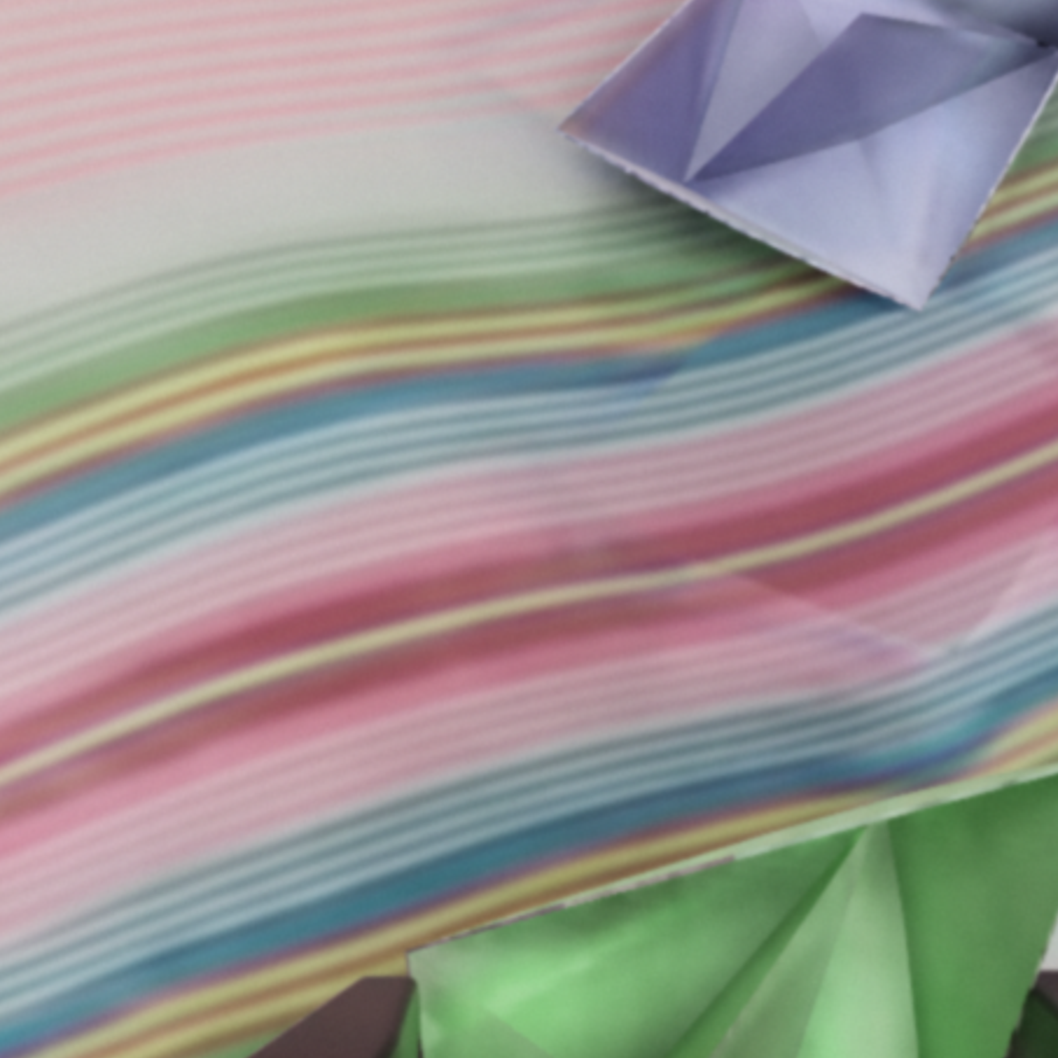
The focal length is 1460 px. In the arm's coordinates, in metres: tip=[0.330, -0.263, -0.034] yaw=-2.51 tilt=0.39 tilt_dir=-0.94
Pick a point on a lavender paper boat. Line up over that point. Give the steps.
Lavender paper boat: at (876, 103)
Going straight down, the gripper lands at: (651, 972)
Offset right in the picture ≈ 0.028 m
Offset up in the picture ≈ 0.101 m
Picture right, in the arm's axes = (cos(yaw), sin(yaw)) = (cos(-2.51), sin(-2.51)) = (-0.807, -0.590)
Picture up, in the arm's axes = (-sin(yaw), cos(yaw)) = (0.590, -0.807)
Move = offset right × picture right + offset up × picture up = 0.028 × (-0.807, -0.590) + 0.101 × (0.590, -0.807) = (0.037, -0.098) m
Target = tip + move = (0.330, -0.263) + (0.037, -0.098) = (0.367, -0.361) m
Length of the move = √(0.037² + (-0.098)²) = 0.105 m
Lined up already (within 0.02 m)? 0.105 ≥ 0.02, so no
